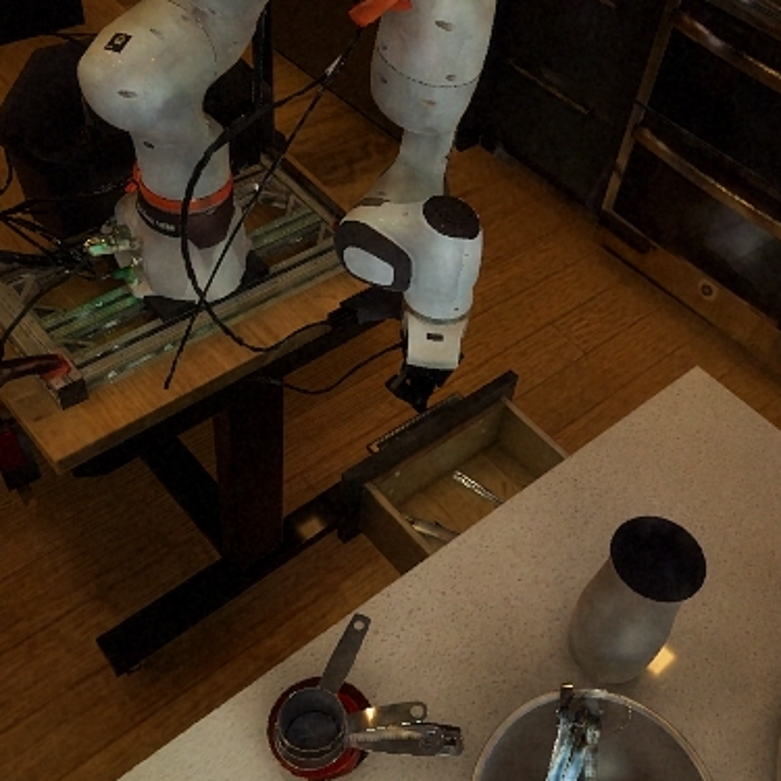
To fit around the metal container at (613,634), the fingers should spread 3.0 in.
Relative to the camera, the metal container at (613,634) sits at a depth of 29.7 in.
